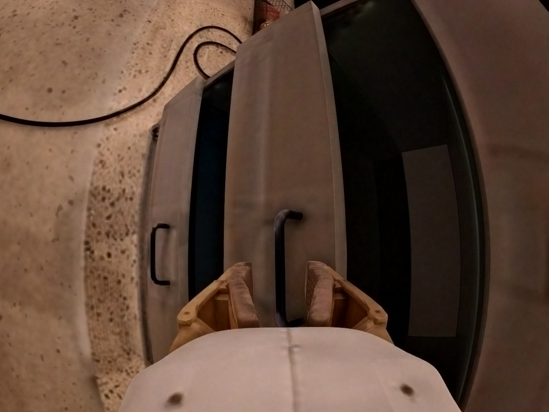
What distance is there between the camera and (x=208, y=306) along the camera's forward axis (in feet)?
0.360

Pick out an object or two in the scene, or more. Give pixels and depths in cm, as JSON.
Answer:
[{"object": "black wire basket", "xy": [255, 26], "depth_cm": 92.5}]

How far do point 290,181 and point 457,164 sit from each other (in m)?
0.420

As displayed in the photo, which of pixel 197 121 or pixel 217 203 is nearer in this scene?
pixel 197 121

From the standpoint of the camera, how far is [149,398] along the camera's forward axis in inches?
1.25

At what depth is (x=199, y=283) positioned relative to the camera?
467 mm

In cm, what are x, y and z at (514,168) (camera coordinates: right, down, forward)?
(15.7, -2.5, 10.0)

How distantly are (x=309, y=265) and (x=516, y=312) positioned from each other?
5.96 inches

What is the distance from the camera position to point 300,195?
0.681ft

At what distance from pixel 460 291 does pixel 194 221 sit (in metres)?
0.655

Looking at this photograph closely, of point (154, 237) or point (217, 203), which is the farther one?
point (217, 203)

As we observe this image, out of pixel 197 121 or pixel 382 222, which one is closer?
pixel 197 121

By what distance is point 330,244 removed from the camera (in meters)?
0.183

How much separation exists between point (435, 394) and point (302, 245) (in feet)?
0.559

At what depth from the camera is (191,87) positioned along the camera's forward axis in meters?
0.392

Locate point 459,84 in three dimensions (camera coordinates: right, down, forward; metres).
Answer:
(0.138, -0.091, 0.126)

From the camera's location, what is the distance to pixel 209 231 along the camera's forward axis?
0.506 m

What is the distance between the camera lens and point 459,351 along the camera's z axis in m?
0.338
